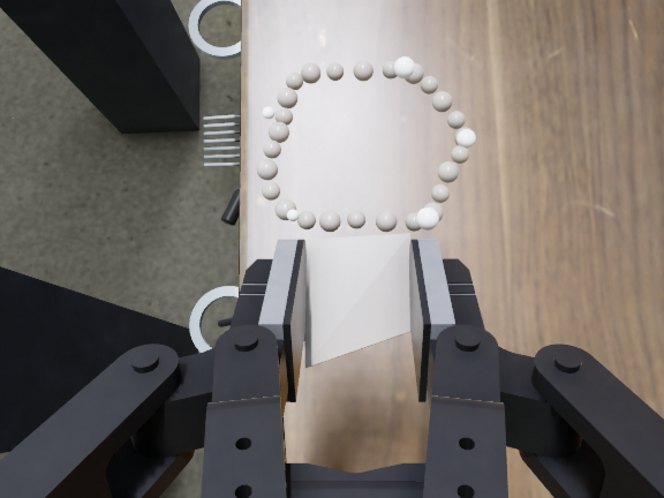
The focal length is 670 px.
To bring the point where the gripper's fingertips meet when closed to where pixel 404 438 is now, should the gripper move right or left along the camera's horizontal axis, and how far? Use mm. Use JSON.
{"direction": "right", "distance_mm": 21}

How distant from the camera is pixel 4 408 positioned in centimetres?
52.5

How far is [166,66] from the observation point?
102.0cm

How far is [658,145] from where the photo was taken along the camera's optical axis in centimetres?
27.7

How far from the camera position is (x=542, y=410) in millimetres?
124

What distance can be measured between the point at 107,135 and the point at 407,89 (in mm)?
1044

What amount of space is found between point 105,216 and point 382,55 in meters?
0.998

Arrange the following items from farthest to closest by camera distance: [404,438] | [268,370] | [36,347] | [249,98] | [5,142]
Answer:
[5,142] → [36,347] → [249,98] → [404,438] → [268,370]

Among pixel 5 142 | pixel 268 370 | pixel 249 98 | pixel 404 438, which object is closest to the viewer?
pixel 268 370

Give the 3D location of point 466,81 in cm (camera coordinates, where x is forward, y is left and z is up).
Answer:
(28.7, -5.8, 7.2)

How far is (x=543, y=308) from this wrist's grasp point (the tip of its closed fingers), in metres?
0.125

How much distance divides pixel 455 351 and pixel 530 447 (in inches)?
0.97

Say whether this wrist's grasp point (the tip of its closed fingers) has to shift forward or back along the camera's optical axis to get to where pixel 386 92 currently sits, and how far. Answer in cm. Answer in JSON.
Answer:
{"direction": "forward", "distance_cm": 11.8}

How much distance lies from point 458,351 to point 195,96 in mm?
1138

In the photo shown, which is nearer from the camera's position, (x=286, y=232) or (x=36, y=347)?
(x=286, y=232)

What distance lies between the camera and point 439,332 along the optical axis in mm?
138

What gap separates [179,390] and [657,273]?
21.3cm

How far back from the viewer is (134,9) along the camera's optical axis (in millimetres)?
879

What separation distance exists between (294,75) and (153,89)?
923 millimetres

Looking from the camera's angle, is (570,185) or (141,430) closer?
(141,430)

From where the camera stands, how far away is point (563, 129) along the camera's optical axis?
11.05 inches

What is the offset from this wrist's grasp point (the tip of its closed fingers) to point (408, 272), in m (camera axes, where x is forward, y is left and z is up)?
(0.004, -0.013, 0.003)

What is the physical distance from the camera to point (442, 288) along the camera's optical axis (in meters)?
0.148

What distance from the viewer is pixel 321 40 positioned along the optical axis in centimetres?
29.4

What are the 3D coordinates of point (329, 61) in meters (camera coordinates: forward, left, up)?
(0.292, 0.001, 0.081)

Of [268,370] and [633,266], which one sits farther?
[633,266]

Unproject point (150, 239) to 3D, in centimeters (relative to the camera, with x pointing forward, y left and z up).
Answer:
(118.4, 31.6, 1.7)
